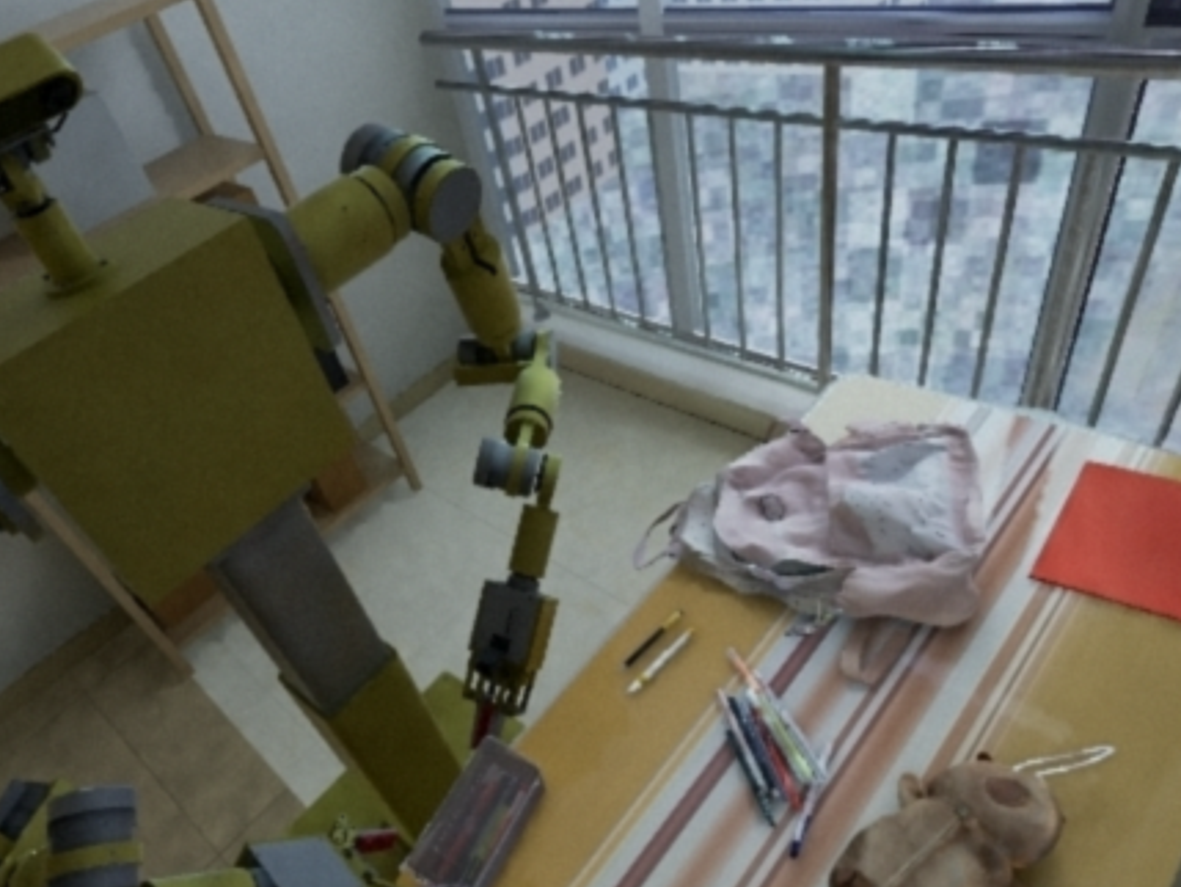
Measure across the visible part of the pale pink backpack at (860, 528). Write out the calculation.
Physical span ≈ 39.5 cm
Edges: (733, 462), (979, 590)
Span in pixels = √((979 − 733)² + (590 − 462)²) = 277 px
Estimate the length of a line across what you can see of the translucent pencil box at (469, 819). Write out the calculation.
Physical span ≈ 10.4 cm
Edges: (443, 804), (514, 844)
Span in pixels = √((514 − 443)² + (844 − 804)²) = 81 px
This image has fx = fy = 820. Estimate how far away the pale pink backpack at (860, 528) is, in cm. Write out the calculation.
Depth = focal length × physical span / span in pixels = 820 × 39.5 / 277 = 116.9 cm
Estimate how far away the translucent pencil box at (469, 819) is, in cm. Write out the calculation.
Depth = focal length × physical span / span in pixels = 820 × 10.4 / 81 = 105.3 cm
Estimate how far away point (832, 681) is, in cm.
107.2
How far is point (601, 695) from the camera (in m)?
1.140
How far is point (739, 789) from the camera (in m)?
1.002
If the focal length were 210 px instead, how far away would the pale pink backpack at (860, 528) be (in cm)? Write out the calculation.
Depth = focal length × physical span / span in pixels = 210 × 39.5 / 277 = 29.9 cm
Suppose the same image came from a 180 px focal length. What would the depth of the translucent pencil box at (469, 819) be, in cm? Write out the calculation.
Depth = focal length × physical span / span in pixels = 180 × 10.4 / 81 = 23.1 cm
